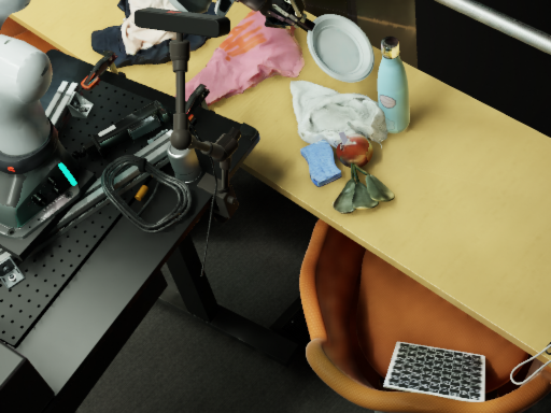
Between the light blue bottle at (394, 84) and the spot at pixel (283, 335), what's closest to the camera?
That would be the light blue bottle at (394, 84).
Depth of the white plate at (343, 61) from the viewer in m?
Somewhere near 2.21 m.
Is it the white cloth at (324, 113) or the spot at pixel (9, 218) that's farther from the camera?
I think the white cloth at (324, 113).
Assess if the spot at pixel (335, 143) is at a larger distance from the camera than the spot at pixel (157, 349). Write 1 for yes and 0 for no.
0
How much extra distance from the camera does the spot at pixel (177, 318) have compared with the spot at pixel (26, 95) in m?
About 1.24 m further away.
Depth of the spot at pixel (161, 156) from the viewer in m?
Close to 2.00 m.
